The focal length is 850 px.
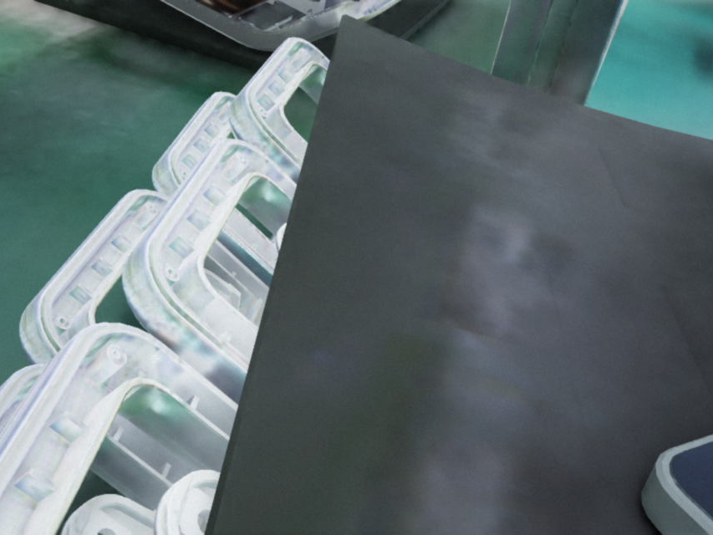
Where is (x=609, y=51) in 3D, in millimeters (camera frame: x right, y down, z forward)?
(187, -160, 631)

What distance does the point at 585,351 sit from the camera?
0.587ft

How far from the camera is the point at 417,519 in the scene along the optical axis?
12.7 centimetres

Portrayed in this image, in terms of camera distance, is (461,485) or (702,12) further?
(702,12)

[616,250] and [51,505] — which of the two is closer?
[51,505]

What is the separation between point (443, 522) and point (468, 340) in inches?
1.94

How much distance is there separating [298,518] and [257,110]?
0.150 meters

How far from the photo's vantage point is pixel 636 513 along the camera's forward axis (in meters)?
0.141

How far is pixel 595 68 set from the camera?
335 mm

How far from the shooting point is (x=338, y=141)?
227 millimetres

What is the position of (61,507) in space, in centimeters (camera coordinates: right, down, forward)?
(-4.2, 3.4, 12.1)

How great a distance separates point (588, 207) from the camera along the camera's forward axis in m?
0.244

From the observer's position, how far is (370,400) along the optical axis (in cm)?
14.6

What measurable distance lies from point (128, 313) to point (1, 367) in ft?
0.152

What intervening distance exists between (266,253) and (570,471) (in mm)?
149

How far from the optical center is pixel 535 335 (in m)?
0.179

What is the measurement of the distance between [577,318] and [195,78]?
0.324 m

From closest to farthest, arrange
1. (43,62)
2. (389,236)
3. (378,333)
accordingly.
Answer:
(378,333) → (389,236) → (43,62)

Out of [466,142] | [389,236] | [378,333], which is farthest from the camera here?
[466,142]

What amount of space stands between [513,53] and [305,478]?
25.6 centimetres

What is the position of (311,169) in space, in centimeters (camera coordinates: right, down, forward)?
(-1.1, -2.4, 20.9)

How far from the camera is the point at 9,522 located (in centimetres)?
12.4

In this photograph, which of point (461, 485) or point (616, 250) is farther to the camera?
point (616, 250)
